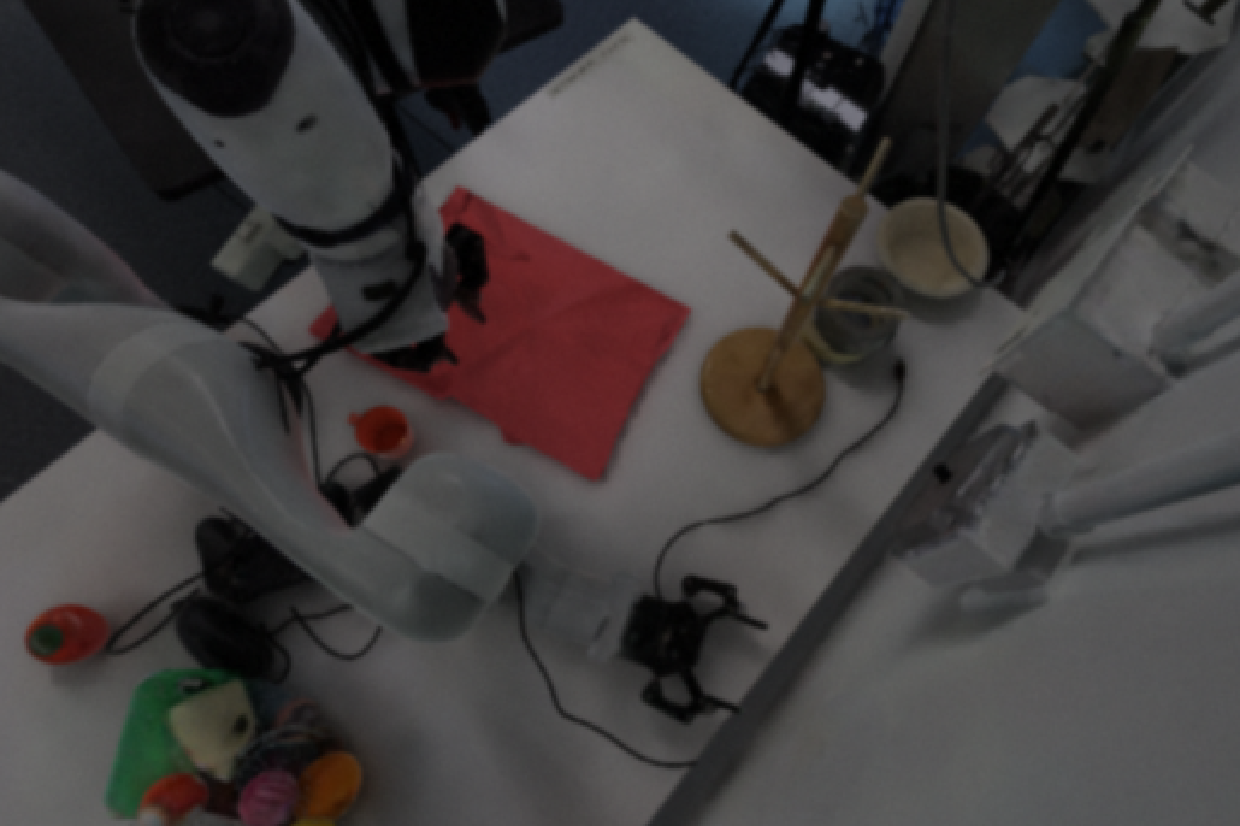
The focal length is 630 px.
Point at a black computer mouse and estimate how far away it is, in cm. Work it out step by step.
Position in the image: (246, 651)
Edge pixels: (186, 604), (258, 676)
Size in pixels = sqrt((258 - 186)^2 + (676 - 604)^2) = 102 px
Real size: about 11.2 cm
Distance from the camera = focal length * real size / size in pixels = 630 * 11.2 / 102 = 69.2 cm
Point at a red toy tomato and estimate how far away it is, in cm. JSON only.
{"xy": [63, 639], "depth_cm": 62.1}
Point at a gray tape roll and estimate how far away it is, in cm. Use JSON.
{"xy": [839, 335], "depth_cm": 79.1}
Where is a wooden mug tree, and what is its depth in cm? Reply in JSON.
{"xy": [745, 398], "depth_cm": 80.0}
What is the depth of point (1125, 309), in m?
0.463
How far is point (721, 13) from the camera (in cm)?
198.7
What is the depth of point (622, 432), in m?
0.785
